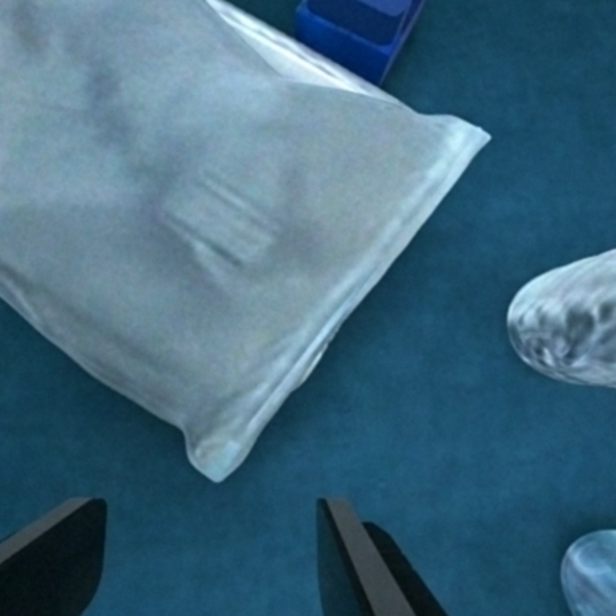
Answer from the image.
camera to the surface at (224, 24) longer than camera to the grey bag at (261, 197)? yes
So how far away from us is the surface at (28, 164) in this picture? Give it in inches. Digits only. 4.3
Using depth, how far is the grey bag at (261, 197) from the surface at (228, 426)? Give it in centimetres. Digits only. 9.6
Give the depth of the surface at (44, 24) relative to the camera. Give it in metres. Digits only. 0.121
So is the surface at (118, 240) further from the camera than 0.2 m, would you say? no
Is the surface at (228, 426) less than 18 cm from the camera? yes
